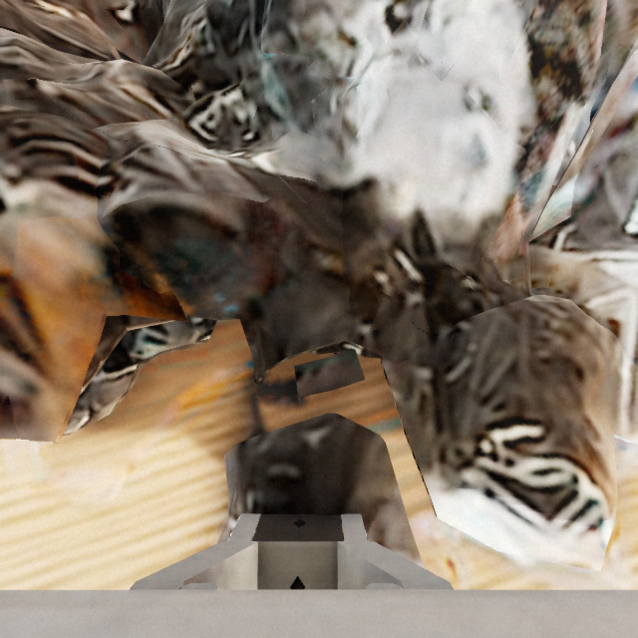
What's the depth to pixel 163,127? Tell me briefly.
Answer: Its depth is about 4.1 inches.
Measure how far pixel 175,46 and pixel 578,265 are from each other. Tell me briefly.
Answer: About 5.7 inches.
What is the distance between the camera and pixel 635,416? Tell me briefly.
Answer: Estimated at 4.4 inches.
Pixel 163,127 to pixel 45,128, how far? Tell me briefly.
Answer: Looks like 1.2 inches.
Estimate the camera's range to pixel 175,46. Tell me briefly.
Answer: I'd estimate 4.9 inches.
